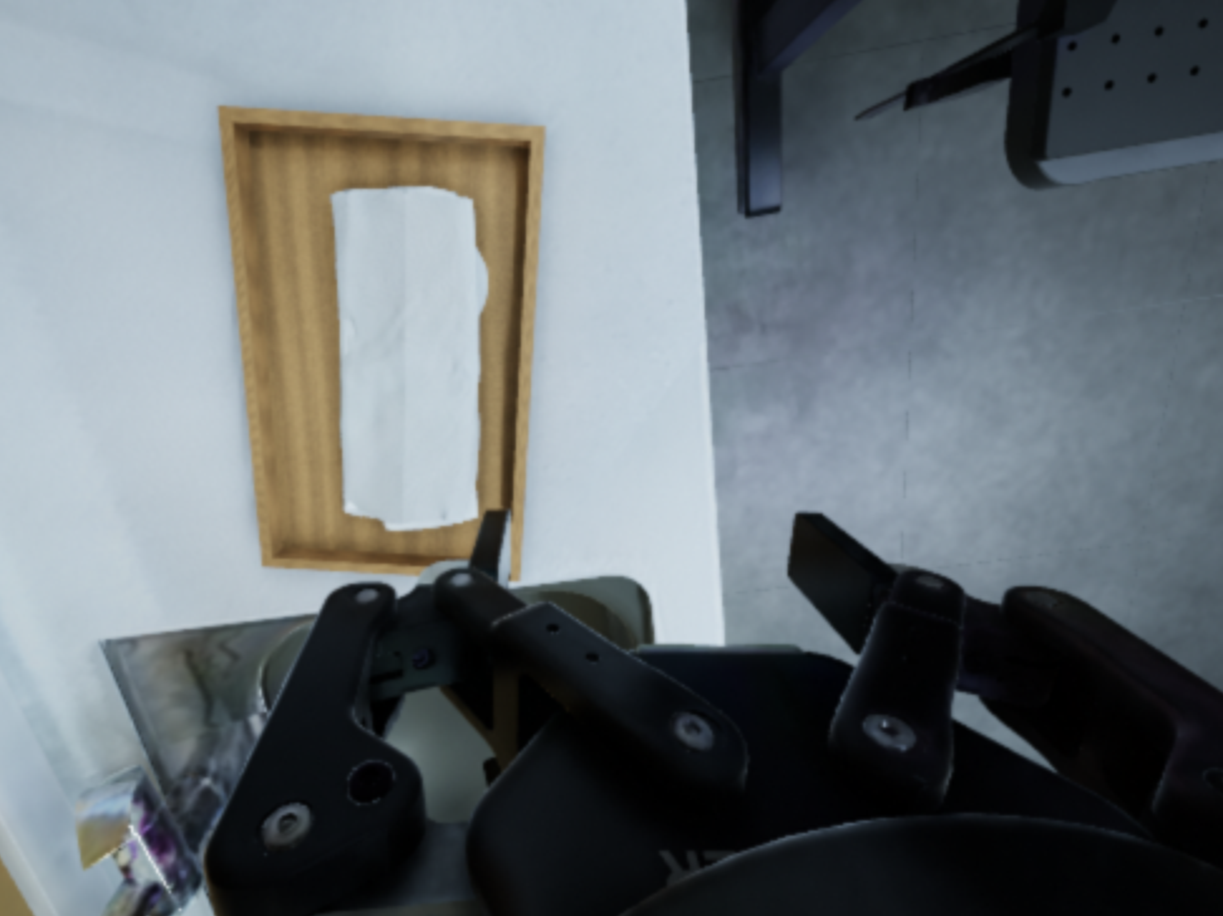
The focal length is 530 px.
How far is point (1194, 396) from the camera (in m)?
1.232
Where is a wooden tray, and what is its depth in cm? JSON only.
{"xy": [527, 368], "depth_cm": 34.6}
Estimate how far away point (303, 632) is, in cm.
53.0
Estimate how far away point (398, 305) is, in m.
0.333
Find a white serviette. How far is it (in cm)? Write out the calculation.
Position in the image: (429, 255)
Edge pixels: (406, 186), (421, 528)
Size in the image = √((421 - 406)² + (528 - 186)²) = 342 px
Physical size ≈ 22.0 cm
Distance = focal length · physical size / size in the image = 530 · 22.0 / 342 = 34.1 cm
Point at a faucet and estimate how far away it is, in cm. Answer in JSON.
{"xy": [159, 866], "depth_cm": 42.7}
